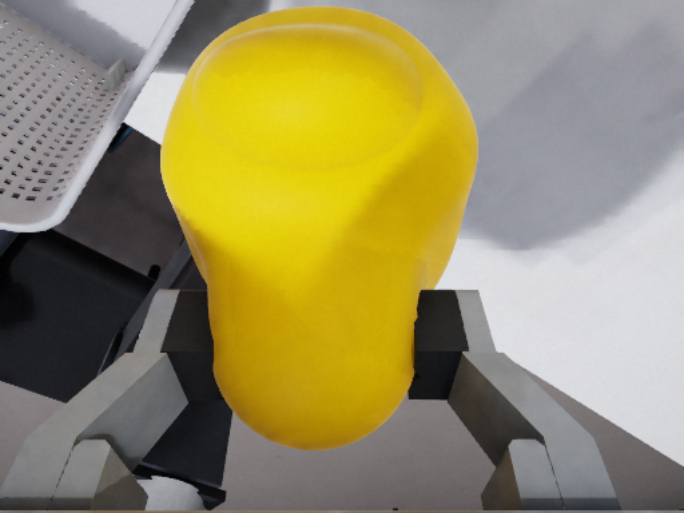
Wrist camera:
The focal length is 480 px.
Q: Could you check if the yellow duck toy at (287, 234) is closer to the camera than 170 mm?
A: Yep
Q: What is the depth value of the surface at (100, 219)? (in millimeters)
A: It's about 1234 mm away.
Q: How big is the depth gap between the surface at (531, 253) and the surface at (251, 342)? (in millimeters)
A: 270 mm behind.
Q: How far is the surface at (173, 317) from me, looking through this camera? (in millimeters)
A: Approximately 93 mm.
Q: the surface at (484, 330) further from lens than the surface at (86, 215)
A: Nope
